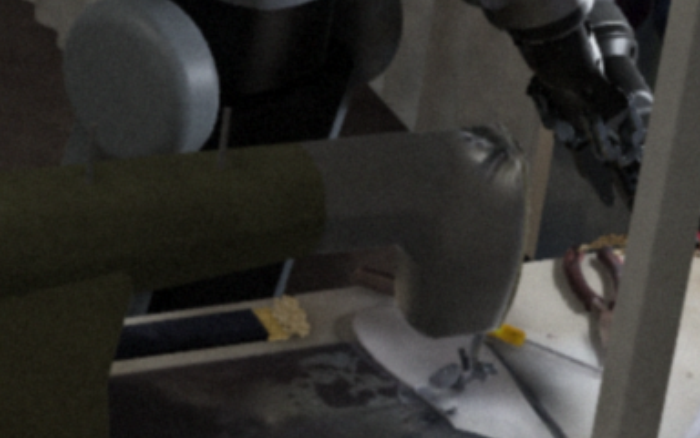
The dark belt at [201, 333] is at a depth of 301 cm.
The surface at [575, 152] and the sewing machine at [119, 225] are 40 cm apart.
The segment joining the dark belt at [201, 333] and the surface at [239, 241] has a length of 25 cm.
The estimated depth of the sewing machine at [119, 225] from the camera is 272 cm.
The direct distance between the surface at [77, 389] and the surface at [372, 181] works out to 26 cm.
The depth of the surface at [372, 181] is 280 cm.
